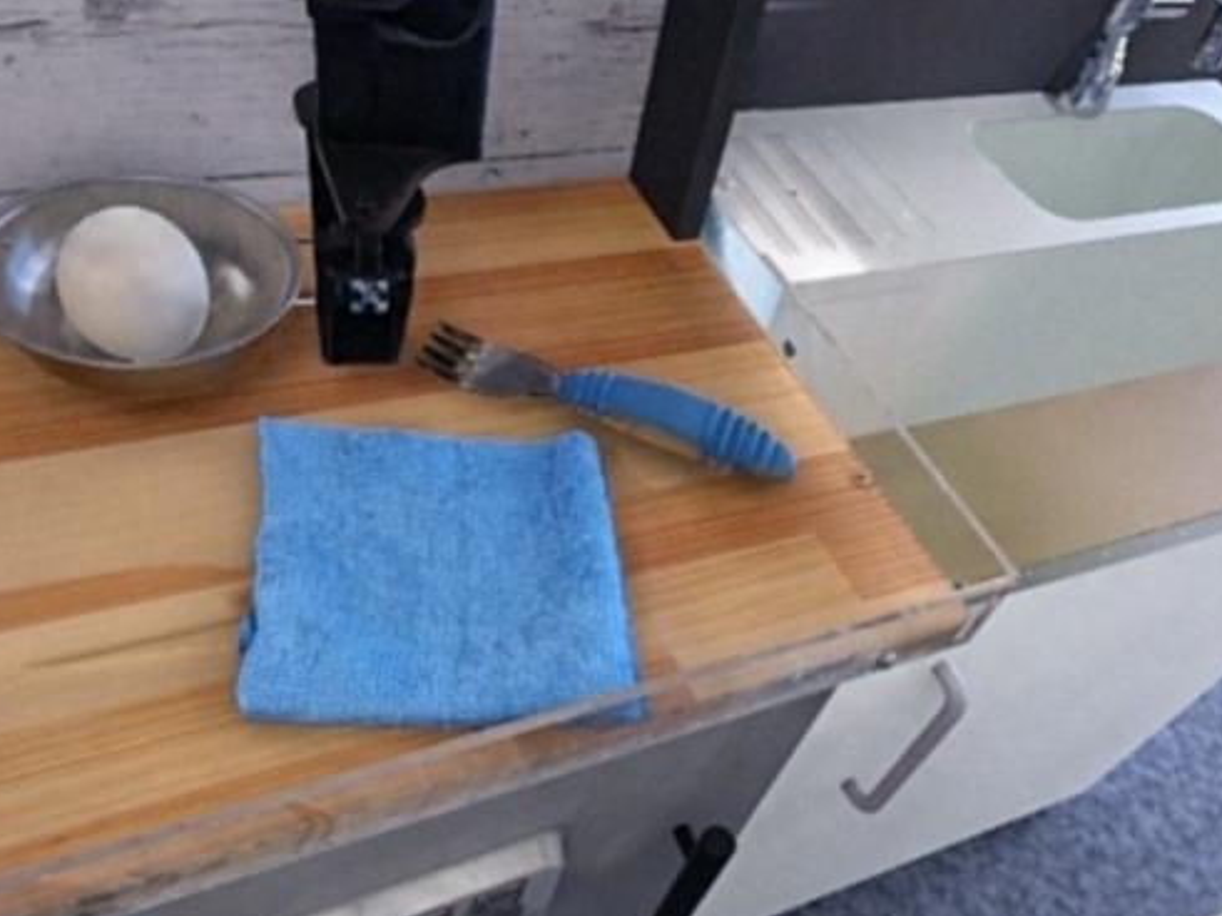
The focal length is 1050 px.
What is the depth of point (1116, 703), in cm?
70.4
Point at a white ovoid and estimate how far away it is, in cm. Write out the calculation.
Location: (118, 252)
Endpoints: (57, 283), (206, 283)
Apparent size = 206 − 57 = 149 px
Actual size ≈ 4.4 cm
Depth = focal length × actual size / apparent size = 1050 × 4.4 / 149 = 31.0 cm
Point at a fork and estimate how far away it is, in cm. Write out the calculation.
Location: (608, 399)
Endpoints: (445, 349), (793, 458)
Apparent size = √((793 − 445)² + (458 − 349)²) = 365 px
Actual size ≈ 12.7 cm
Depth = focal length × actual size / apparent size = 1050 × 12.7 / 365 = 36.5 cm
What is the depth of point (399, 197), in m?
0.284
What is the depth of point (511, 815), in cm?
37.2
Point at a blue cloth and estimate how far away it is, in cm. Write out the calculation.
Location: (394, 593)
Endpoints: (256, 570), (626, 587)
Apparent size = √((626 − 256)² + (587 − 570)²) = 370 px
Actual size ≈ 10.6 cm
Depth = focal length × actual size / apparent size = 1050 × 10.6 / 370 = 30.1 cm
